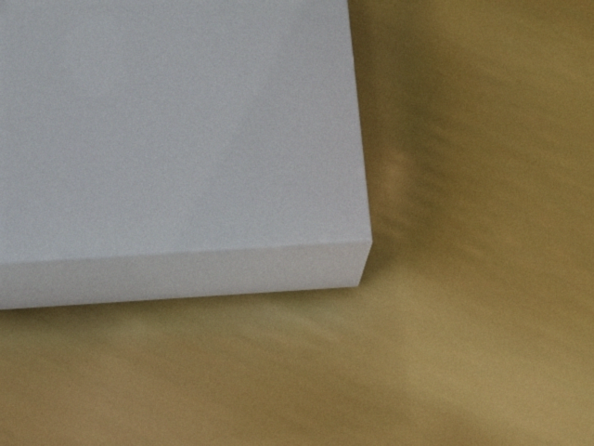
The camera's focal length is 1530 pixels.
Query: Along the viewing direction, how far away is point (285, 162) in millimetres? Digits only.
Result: 639
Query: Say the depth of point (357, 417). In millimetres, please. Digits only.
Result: 661
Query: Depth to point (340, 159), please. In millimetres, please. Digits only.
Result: 641
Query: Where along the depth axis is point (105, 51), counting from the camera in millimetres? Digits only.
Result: 653
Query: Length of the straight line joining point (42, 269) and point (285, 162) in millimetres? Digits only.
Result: 110
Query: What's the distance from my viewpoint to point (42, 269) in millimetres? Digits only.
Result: 624
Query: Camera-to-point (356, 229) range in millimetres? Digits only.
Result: 630
